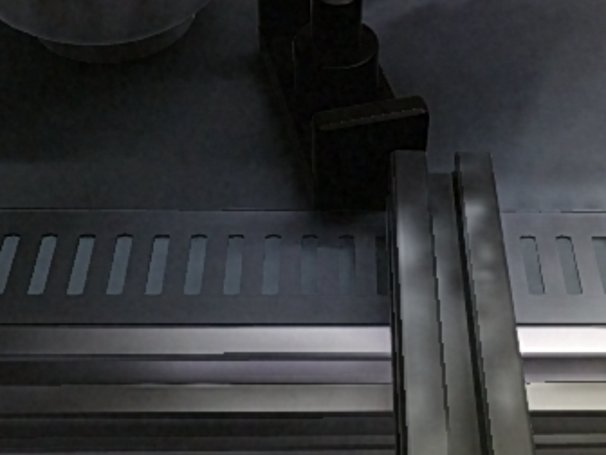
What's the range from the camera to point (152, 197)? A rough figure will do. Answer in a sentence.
The image puts point (152, 197) at a depth of 31 centimeters.
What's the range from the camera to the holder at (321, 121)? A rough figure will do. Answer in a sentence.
The image puts the holder at (321, 121) at a depth of 28 centimeters.
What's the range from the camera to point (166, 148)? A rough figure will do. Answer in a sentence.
The image puts point (166, 148) at a depth of 33 centimeters.
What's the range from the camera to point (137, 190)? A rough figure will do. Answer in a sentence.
The image puts point (137, 190) at a depth of 31 centimeters.
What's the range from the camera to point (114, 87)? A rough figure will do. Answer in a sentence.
The image puts point (114, 87) at a depth of 35 centimeters.
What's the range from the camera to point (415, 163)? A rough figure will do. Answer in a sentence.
The image puts point (415, 163) at a depth of 28 centimeters.
